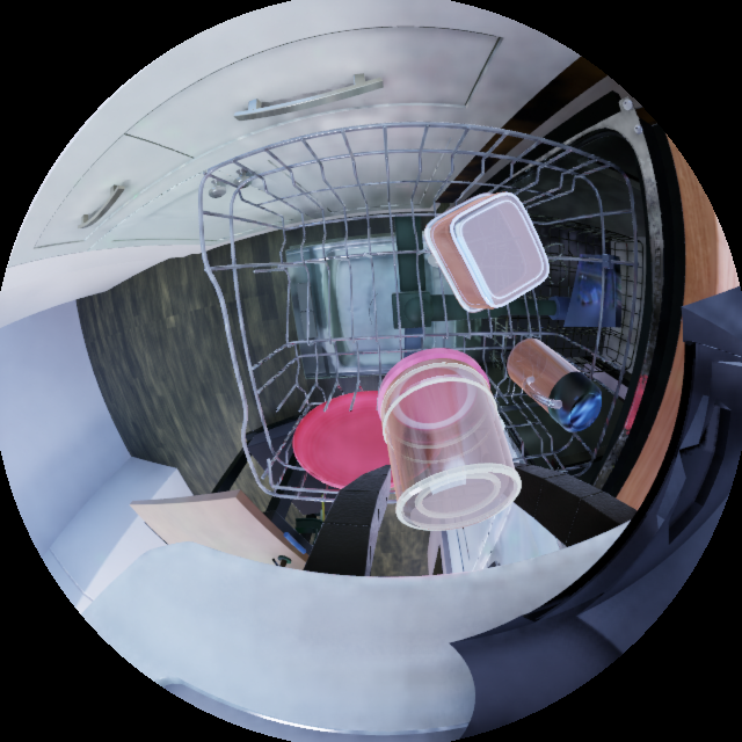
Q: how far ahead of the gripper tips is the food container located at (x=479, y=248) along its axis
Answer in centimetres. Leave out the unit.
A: 8.2
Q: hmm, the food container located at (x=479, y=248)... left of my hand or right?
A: right
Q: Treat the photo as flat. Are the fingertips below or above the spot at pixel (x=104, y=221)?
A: below
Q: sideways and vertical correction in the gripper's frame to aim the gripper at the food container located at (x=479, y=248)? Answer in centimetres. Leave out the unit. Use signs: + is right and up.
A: [5.7, 17.8]
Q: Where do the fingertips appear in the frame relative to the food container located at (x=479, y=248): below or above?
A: below
